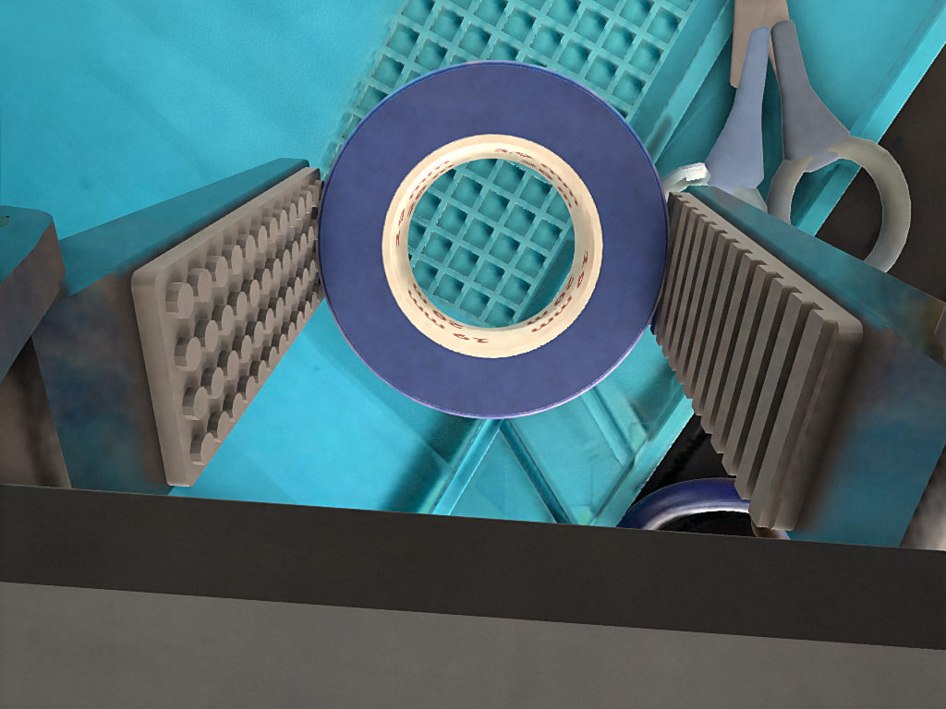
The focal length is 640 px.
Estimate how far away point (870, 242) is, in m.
0.170
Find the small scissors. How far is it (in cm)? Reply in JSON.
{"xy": [758, 20], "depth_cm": 14.6}
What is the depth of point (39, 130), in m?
0.167
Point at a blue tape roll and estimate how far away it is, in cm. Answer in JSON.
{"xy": [471, 101], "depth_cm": 9.3}
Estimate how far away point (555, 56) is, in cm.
15.8
